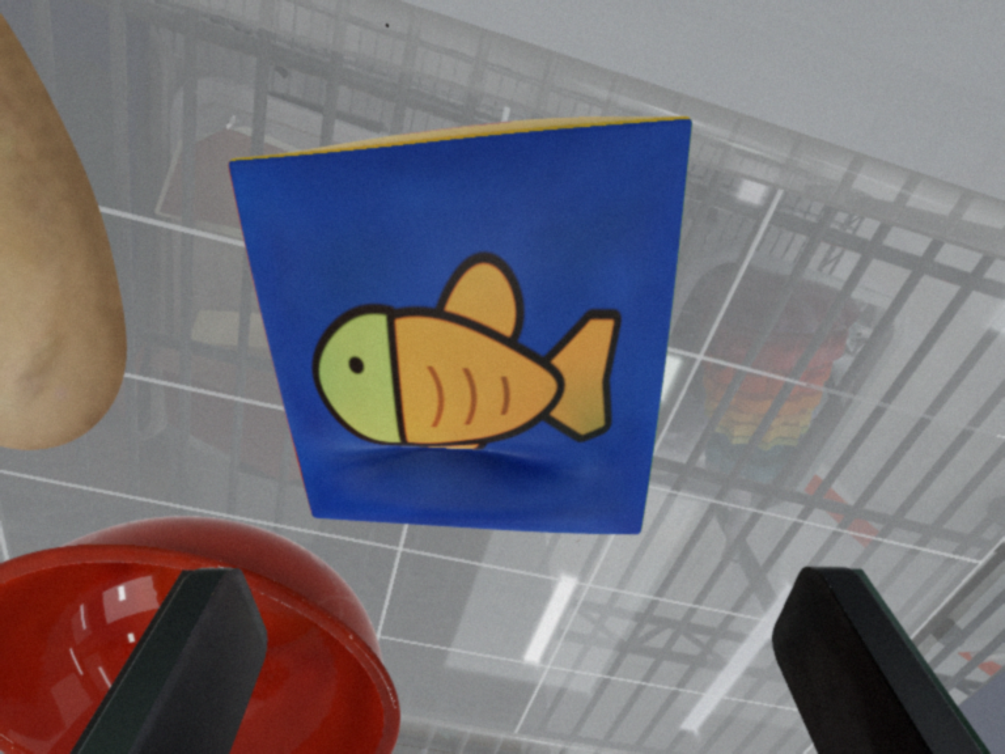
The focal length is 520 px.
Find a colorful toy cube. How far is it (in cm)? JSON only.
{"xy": [463, 356], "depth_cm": 9.0}
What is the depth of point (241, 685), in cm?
7.9
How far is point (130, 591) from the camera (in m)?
0.226
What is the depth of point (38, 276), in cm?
13.1
